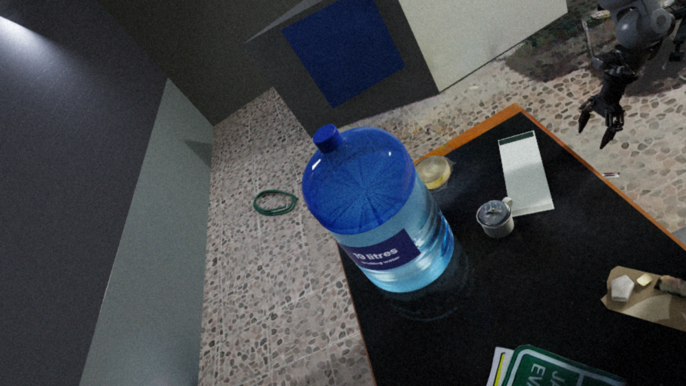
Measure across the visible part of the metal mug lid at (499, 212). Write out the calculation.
Physical size ≈ 7.3 cm
Opposite edges: (479, 212), (510, 212)
Size in the image = 510 - 479 = 31 px
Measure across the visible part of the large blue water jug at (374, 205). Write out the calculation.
Physical size ≈ 24.3 cm
Opposite edges: (329, 231), (421, 179)
Size in the image = sqrt((421 - 329)^2 + (231 - 179)^2) = 106 px
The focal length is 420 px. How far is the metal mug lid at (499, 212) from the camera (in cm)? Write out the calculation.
Distance = focal length * physical size / size in the image = 420 * 7.3 / 31 = 98.9 cm
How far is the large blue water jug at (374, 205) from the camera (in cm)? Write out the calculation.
Distance = focal length * physical size / size in the image = 420 * 24.3 / 106 = 96.3 cm
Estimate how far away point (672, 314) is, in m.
0.776
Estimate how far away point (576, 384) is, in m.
0.785
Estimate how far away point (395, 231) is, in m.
0.930
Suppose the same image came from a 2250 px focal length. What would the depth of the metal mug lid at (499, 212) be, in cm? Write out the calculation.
Distance = focal length * physical size / size in the image = 2250 * 7.3 / 31 = 529.8 cm
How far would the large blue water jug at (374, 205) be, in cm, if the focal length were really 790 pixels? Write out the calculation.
Distance = focal length * physical size / size in the image = 790 * 24.3 / 106 = 181.1 cm
